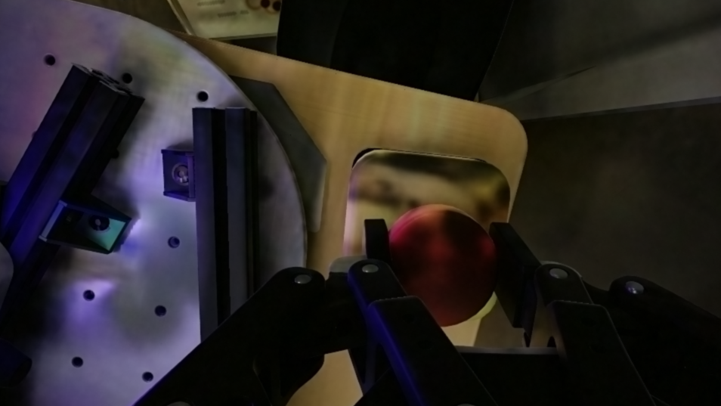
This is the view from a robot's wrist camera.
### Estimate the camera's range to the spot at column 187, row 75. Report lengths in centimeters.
Roughly 23.3 centimeters

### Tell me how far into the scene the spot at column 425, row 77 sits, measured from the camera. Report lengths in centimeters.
Roughly 112.8 centimeters

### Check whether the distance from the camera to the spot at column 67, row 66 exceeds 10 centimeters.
Yes

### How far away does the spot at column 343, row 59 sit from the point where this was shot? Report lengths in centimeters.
Roughly 112.5 centimeters

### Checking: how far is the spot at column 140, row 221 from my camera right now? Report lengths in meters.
Roughly 0.244 meters

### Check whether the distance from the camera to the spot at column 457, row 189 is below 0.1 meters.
No

